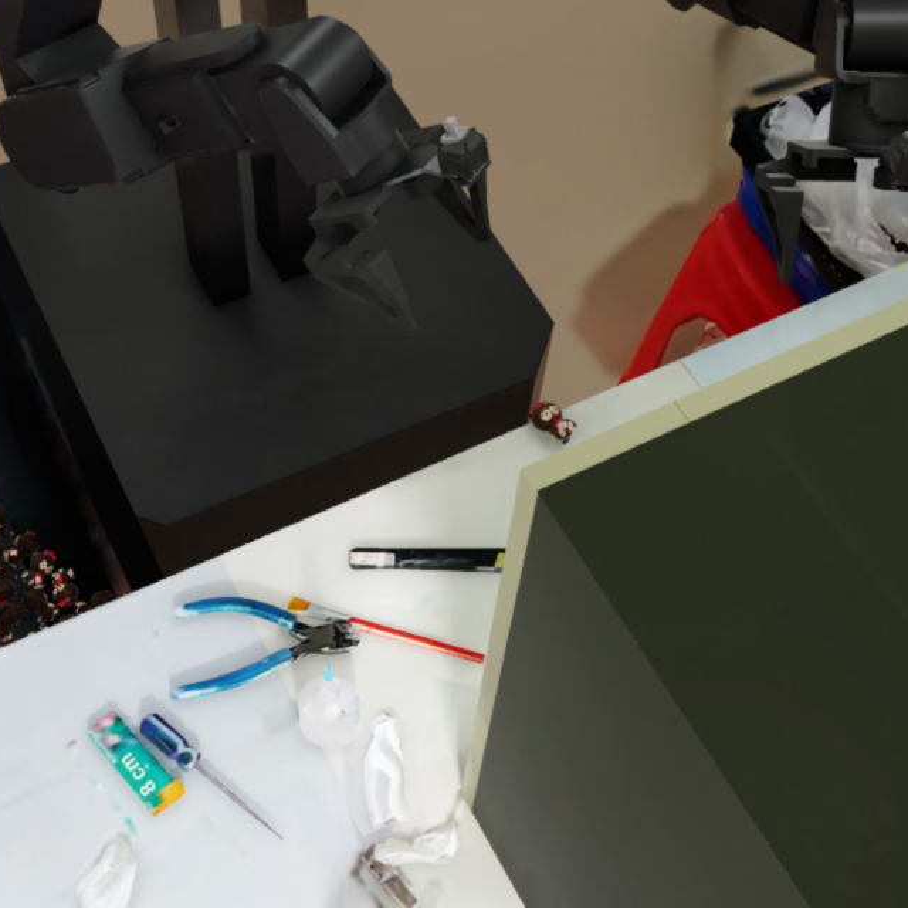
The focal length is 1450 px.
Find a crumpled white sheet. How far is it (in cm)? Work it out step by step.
Location: (443, 847)
Edges: (380, 862), (456, 840)
Size in the image = √((456 - 380)² + (862 - 840)²) = 79 px
Actual size ≈ 5.4 cm
Depth = focal length · actual size / size in the image = 1450 · 5.4 / 79 = 99.1 cm
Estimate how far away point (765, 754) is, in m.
0.560
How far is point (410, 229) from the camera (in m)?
1.887
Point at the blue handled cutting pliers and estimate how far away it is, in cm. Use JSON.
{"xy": [328, 640], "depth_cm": 102.2}
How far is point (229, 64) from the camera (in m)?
1.005
